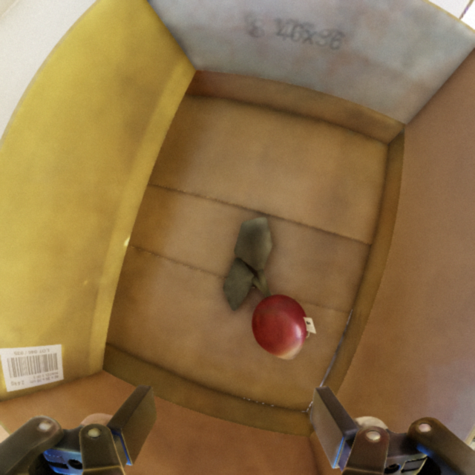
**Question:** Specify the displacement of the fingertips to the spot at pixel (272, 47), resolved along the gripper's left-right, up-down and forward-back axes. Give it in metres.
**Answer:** 0.041m right, 0.303m up and 0.084m forward

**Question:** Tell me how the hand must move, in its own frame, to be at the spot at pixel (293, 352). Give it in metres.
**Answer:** 0.066m right, 0.040m down and 0.145m forward

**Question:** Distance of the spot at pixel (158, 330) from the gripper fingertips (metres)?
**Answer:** 0.271m

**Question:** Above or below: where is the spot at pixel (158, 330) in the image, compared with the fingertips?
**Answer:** above

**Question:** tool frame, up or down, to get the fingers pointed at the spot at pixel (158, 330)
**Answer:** down

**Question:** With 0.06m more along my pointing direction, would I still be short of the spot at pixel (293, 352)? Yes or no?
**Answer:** yes

